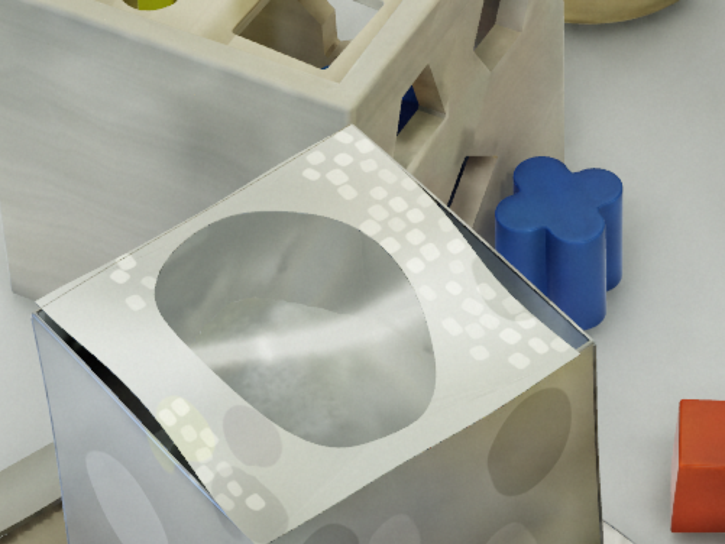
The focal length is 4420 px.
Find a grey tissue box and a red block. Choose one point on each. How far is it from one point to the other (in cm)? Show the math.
Grey tissue box: pixel (243, 363), depth ~ 118.1 cm
Red block: pixel (708, 483), depth ~ 135.6 cm
Gap across the image ~ 14.3 cm
Depth gap = 135.6 - 118.1 = 17.5 cm
Distance = sqrt(gap across the image**2 + depth gap**2) = sqrt(14.3**2 + 17.5**2) = 22.6 cm
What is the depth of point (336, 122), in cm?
131.3
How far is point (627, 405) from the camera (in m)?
1.413
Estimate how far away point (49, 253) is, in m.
1.435
